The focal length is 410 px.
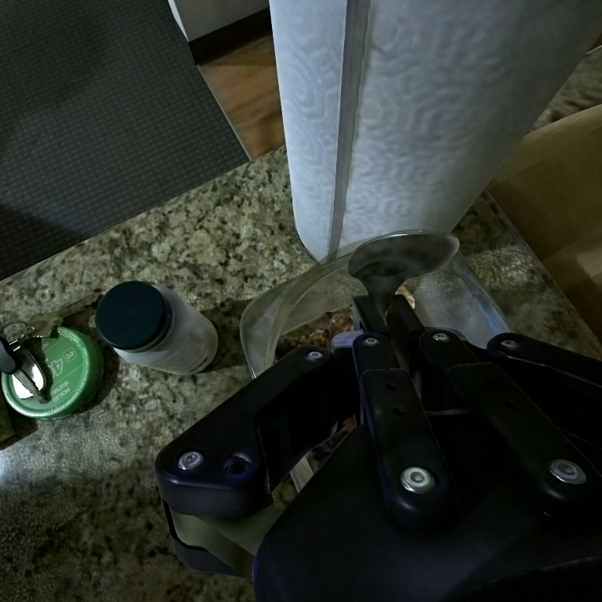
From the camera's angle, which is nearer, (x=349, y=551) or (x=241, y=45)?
(x=349, y=551)

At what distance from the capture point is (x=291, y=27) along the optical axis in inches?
5.94

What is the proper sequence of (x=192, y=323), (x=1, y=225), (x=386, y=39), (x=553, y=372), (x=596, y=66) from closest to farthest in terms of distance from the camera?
1. (x=553, y=372)
2. (x=386, y=39)
3. (x=192, y=323)
4. (x=596, y=66)
5. (x=1, y=225)

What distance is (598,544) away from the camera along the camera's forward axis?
0.07 m

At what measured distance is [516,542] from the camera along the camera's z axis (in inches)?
2.58

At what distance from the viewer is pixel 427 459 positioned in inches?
2.92

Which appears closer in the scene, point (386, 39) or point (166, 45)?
point (386, 39)

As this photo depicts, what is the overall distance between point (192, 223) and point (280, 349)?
0.16m

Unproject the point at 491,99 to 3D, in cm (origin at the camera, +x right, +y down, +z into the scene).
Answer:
(7.0, -7.4, 15.0)

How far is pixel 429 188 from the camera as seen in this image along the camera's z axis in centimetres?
20.8

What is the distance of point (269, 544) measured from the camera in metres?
0.07

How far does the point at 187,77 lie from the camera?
1.59 meters

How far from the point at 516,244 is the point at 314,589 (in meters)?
0.34

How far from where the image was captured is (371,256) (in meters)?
0.14

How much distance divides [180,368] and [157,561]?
13.9 cm

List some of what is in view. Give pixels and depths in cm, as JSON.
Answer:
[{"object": "metal spoon", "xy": [378, 262], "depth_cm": 14.9}, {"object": "keys", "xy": [26, 377], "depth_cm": 30.2}, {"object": "green lid", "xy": [81, 377], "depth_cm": 30.9}]

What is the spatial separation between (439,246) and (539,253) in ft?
1.23

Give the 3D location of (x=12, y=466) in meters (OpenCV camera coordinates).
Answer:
(-0.219, 0.126, 0.309)
